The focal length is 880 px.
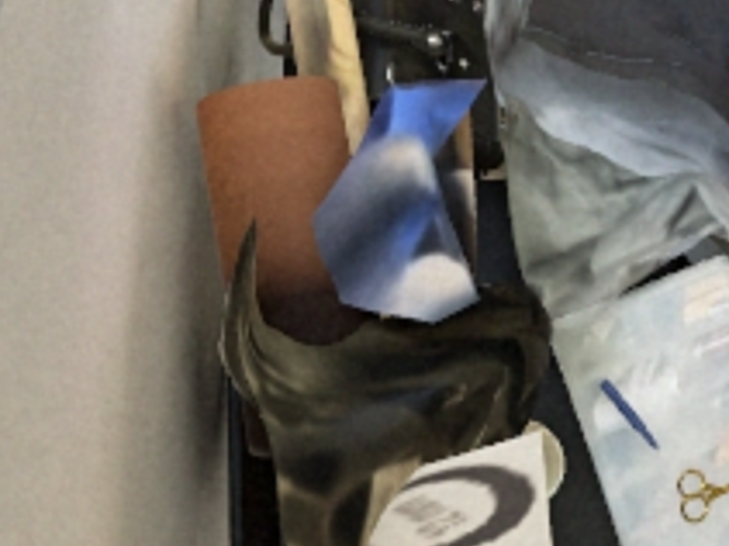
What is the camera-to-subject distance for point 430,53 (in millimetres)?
686

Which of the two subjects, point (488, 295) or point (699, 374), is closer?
point (488, 295)

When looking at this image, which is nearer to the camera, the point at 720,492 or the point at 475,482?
the point at 475,482

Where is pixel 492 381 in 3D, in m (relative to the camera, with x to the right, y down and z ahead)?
(0.089, 0.075, 0.599)

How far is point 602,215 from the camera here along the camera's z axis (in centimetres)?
77.3

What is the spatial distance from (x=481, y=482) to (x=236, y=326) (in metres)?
0.19

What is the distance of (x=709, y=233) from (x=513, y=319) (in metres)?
0.25

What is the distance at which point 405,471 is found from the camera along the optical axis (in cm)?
57.7

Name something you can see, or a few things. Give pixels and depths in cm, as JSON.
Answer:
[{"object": "reddish-brown material", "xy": [305, 146], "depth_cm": 59.6}]

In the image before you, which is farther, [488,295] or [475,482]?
[488,295]

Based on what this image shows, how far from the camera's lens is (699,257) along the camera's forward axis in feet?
2.54

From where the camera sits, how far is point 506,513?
57.0cm

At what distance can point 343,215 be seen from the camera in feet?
1.93

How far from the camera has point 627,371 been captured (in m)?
0.74

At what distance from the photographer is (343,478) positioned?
1.834 feet

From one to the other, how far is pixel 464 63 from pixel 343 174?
0.650ft

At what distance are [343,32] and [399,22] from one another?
0.09 metres

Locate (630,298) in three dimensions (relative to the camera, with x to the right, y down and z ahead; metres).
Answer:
(0.237, 0.026, 0.758)
